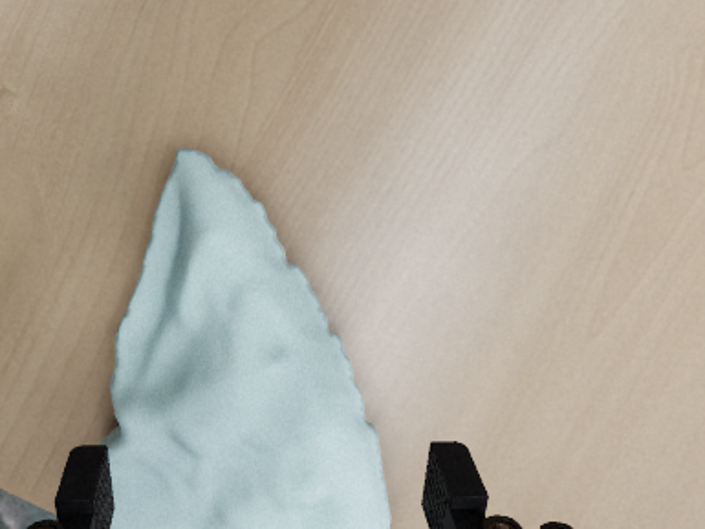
more distant: the pale mint cloth @ 249,394 or the point at 453,103: the point at 453,103
distance between the point at 141,324 and the point at 478,352: 126 mm
further back: the point at 182,255 or the point at 535,240: the point at 535,240
the point at 141,324 distance to camera: 251 mm
spatial distance the point at 535,240 to the point at 561,350: 43 mm
lens-to-point at 561,350 distance: 287 mm
the point at 509,11 depth value: 278 mm
